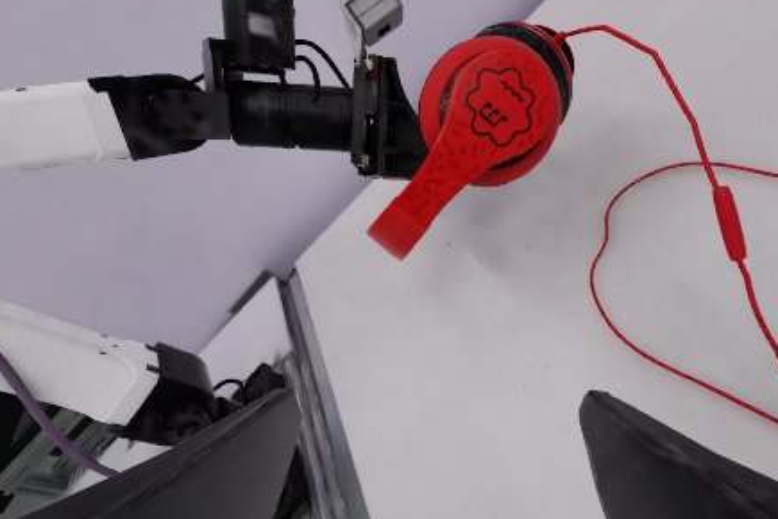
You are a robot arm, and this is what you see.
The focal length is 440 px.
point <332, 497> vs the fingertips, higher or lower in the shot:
Lower.
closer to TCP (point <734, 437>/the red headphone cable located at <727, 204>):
The red headphone cable located at <727, 204>.
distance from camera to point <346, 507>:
17 inches.
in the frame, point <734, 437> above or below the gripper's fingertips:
Below.
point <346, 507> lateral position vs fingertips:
4 inches left.
